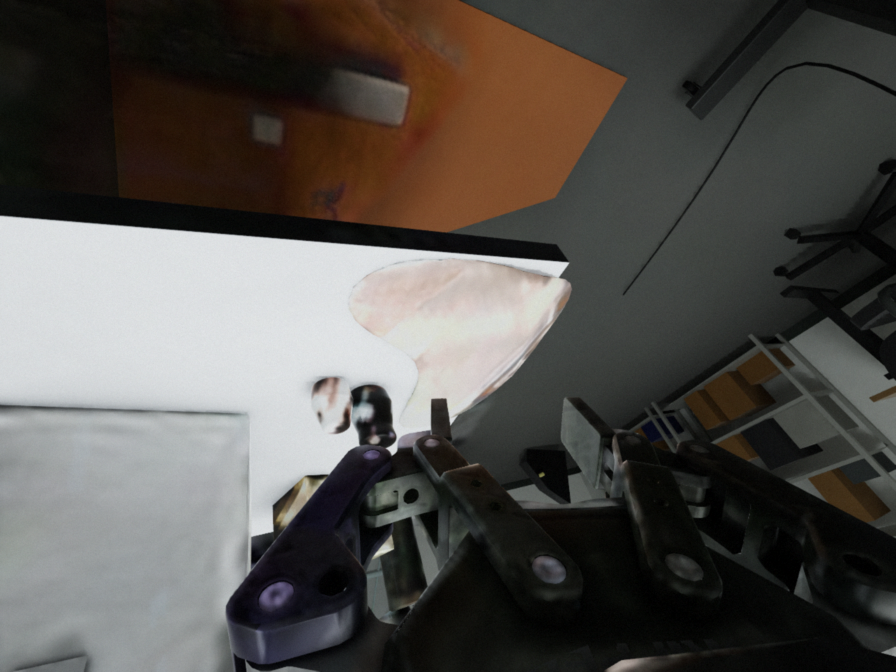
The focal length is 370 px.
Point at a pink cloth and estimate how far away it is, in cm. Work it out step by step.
Location: (490, 322)
Endpoints: (400, 350), (562, 278)
Size in pixels = sqrt((562 - 400)^2 + (350 - 278)^2) = 177 px
Actual size: about 19.3 cm
Depth = focal length * actual size / size in pixels = 370 * 19.3 / 177 = 40.3 cm
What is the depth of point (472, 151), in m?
0.949
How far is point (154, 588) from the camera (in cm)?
29.5
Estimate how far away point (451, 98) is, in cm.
83.3
